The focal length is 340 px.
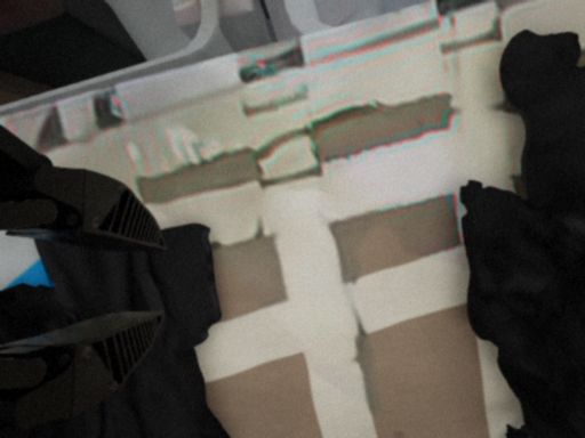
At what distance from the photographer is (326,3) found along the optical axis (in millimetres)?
477

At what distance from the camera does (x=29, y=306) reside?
0.905ft

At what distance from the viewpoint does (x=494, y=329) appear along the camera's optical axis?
0.241 meters

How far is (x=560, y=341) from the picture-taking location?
0.781 feet

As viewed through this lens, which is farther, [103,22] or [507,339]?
[103,22]

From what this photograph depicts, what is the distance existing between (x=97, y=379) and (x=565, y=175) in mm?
280

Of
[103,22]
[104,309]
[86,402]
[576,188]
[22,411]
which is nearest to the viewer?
[22,411]

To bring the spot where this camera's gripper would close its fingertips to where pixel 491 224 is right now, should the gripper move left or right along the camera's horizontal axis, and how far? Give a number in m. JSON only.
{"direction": "right", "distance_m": 0.212}

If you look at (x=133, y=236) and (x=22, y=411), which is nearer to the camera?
(x=22, y=411)

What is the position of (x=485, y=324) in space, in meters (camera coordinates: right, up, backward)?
(0.135, -0.074, -0.241)

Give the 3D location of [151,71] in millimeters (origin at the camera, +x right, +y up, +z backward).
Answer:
(-142, 149, -346)

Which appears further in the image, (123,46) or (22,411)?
(123,46)

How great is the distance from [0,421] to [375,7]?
0.683m

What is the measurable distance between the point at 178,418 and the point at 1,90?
502 millimetres

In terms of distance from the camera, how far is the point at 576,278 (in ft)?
0.759

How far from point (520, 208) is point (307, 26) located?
0.223 m

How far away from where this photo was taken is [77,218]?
11.7 cm

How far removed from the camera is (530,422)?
248mm

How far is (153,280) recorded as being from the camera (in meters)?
0.261

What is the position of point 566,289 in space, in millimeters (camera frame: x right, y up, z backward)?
(186, -48, -233)

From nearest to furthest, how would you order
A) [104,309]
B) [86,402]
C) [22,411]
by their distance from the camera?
[22,411] → [86,402] → [104,309]

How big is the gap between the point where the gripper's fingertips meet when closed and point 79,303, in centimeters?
13.6

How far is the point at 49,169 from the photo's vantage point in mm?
104

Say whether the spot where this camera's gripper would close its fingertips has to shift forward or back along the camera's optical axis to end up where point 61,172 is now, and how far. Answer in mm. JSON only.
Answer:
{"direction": "back", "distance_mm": 67}

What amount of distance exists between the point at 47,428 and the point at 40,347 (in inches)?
9.78

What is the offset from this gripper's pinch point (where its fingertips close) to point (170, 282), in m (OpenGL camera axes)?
(-0.016, -0.017, -0.088)

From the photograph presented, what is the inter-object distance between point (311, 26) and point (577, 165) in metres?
0.227
